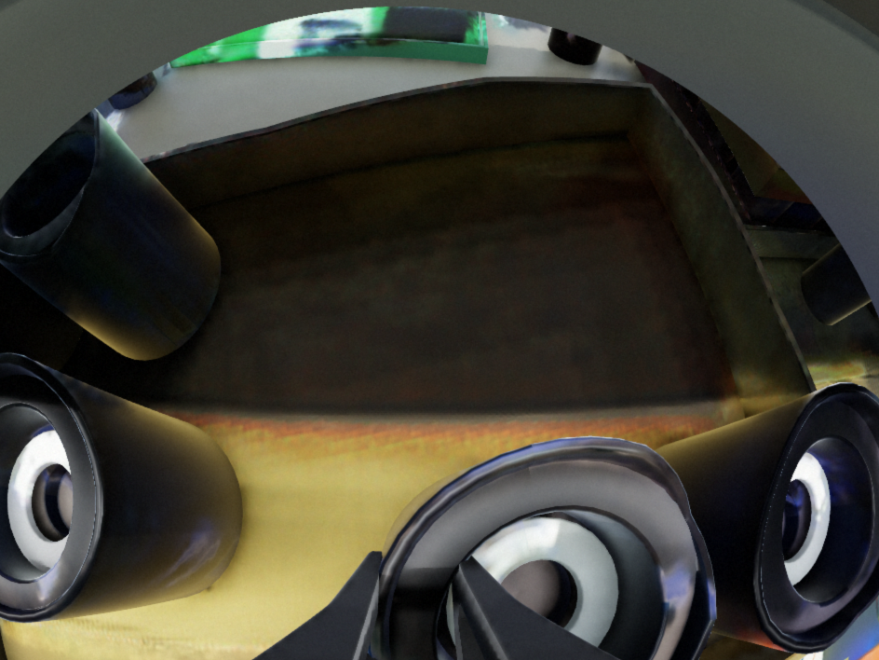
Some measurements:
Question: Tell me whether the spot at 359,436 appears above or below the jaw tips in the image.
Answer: The spot at 359,436 appears above the jaw tips in the image.

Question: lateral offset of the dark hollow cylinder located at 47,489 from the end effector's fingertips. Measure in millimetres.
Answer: From here, 149mm to the left.

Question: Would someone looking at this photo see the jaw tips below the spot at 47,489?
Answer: Yes.

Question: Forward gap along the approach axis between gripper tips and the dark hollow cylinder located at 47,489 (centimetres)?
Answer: Roughly 2.7cm ahead of the tips.

